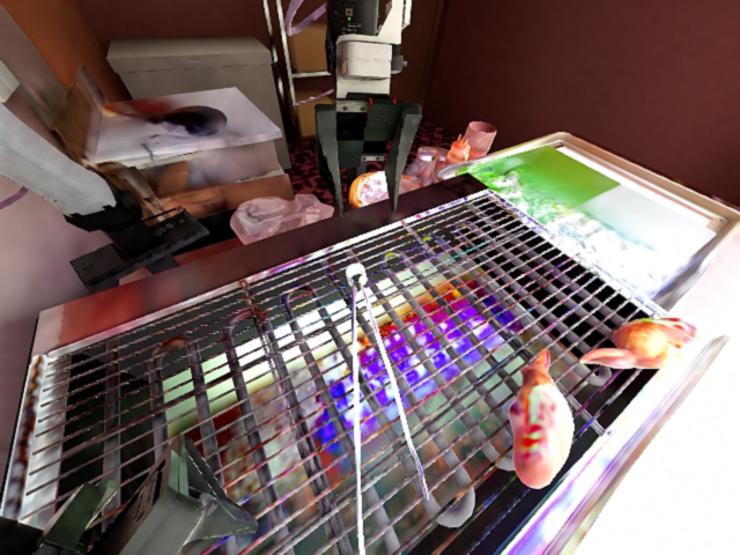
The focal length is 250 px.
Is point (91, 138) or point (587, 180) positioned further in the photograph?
point (91, 138)

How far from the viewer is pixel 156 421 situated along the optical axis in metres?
0.28

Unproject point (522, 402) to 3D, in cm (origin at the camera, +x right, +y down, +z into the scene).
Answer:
(16.2, 13.4, 26.5)

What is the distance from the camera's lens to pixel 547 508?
23.6 cm

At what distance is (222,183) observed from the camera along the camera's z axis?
126.3cm

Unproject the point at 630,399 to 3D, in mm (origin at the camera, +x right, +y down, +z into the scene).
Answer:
(326, 153, 311)

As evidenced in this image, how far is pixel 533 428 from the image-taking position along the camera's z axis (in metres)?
0.24

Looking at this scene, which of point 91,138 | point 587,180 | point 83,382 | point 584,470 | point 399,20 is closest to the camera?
point 399,20

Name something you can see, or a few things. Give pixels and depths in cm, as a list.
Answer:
- plump tapered food (537, 430): 24.0 cm
- rectangular tray (618, 169): 85.5 cm
- grill rack (281, 396): 28.0 cm

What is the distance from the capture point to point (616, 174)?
0.85 meters

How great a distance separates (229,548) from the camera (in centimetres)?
22.1

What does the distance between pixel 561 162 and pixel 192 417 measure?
1209mm

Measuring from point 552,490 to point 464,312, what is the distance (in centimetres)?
34.2

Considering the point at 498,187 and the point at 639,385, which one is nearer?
the point at 639,385

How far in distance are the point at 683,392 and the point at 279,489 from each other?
53.9cm

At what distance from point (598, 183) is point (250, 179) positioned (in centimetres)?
147.8

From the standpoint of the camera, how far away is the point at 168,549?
0.268ft

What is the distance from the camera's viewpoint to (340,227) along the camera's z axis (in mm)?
467
